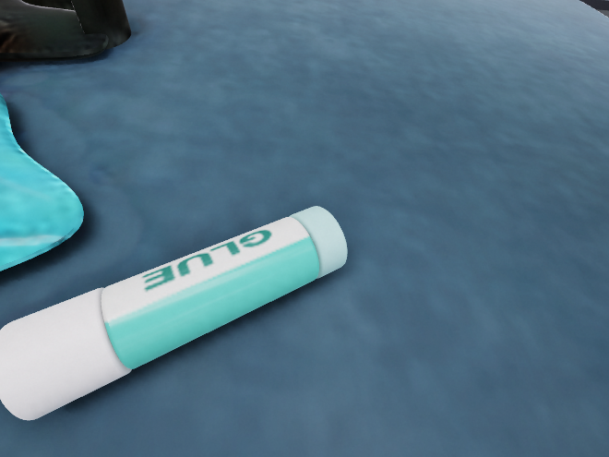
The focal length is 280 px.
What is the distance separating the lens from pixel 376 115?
17.3cm

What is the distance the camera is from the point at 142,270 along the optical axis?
0.094 meters

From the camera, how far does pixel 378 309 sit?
0.105 meters

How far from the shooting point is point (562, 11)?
1.162 feet

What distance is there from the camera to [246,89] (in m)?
0.166

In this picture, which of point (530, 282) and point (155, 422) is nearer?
point (155, 422)

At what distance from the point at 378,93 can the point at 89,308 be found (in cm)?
19.2

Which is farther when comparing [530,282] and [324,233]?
[530,282]

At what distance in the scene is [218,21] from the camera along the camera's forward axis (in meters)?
0.212

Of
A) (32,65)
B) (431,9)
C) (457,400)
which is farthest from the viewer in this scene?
(431,9)

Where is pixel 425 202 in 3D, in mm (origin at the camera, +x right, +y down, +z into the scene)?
(54, -13, 139)

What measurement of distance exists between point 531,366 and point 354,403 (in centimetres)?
6.2

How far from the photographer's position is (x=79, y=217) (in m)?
0.090

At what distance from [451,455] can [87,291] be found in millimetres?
119

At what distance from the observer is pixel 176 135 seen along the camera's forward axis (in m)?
0.134

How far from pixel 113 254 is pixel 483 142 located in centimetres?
19.7

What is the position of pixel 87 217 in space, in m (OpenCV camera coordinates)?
(-0.086, -0.005, 0.100)

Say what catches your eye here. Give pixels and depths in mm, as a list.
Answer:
- glue stick (149, 322): 66 mm
